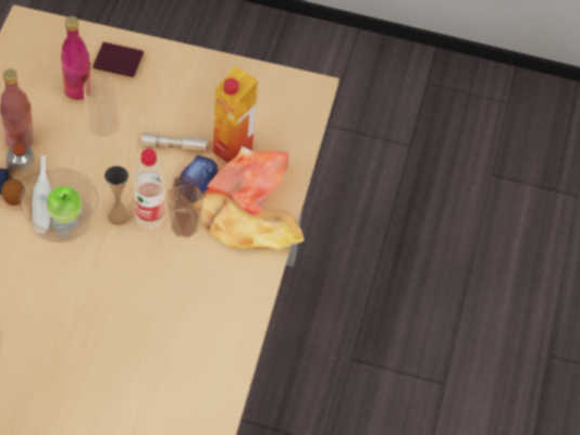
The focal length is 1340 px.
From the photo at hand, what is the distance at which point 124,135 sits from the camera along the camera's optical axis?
2.991 m

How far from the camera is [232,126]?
9.363 ft

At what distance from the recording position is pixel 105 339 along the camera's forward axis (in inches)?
105.88

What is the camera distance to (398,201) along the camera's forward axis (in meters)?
3.824

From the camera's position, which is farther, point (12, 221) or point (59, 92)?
point (59, 92)

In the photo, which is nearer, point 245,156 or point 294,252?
point 245,156

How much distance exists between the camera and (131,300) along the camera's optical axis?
2.746 m

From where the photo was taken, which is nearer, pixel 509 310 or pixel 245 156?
pixel 245 156

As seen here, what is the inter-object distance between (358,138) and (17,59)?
1196mm

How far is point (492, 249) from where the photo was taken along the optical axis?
375.1 centimetres

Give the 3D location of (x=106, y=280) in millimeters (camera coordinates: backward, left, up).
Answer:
(-2770, 381, -129)

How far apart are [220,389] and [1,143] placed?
776mm

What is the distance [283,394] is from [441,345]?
1.472 feet

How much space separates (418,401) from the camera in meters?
3.460

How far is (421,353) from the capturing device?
3543 millimetres

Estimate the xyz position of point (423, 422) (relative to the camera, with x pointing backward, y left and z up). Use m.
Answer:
(-3.427, -0.341, -0.523)

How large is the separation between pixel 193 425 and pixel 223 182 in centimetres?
53.7
